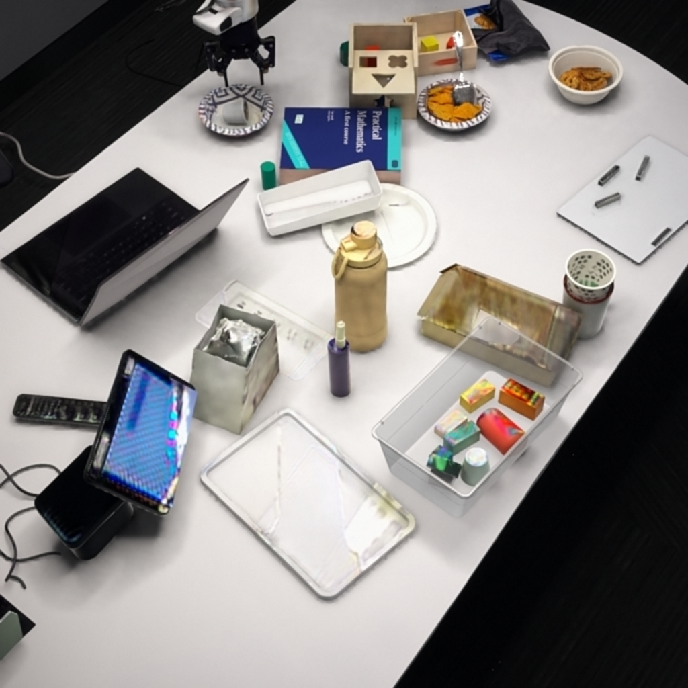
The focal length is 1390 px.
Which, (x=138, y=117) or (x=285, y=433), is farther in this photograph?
(x=138, y=117)

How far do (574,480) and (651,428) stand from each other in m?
0.246

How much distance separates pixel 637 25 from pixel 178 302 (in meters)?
2.256

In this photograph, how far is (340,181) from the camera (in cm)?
271.6

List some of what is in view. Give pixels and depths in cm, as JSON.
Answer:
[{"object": "tablet", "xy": [142, 447], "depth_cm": 220.8}, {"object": "patterned cup", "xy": [594, 264], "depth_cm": 245.1}, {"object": "white plastic tray", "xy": [328, 193], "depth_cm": 271.6}, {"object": "clear plastic bin lid", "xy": [328, 499], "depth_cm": 229.0}, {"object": "black laptop", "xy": [142, 220], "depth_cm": 268.5}]

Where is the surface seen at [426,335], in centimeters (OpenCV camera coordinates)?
(14.8, -1.5, 250.4)

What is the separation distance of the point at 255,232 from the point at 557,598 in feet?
3.502

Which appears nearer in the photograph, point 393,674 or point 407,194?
point 393,674

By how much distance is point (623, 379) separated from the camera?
11.193 ft

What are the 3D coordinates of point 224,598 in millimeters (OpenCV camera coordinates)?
(-188, 400, 2185)

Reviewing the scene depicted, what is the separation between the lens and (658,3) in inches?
170.03

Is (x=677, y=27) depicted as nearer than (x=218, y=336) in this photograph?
No

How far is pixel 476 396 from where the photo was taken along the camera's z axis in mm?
2385

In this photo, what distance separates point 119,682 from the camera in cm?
209.9

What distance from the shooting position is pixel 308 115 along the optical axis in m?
2.816

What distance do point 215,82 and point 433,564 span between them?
4.077ft

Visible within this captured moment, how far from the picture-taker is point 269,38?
2742mm

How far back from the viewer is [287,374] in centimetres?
246.0
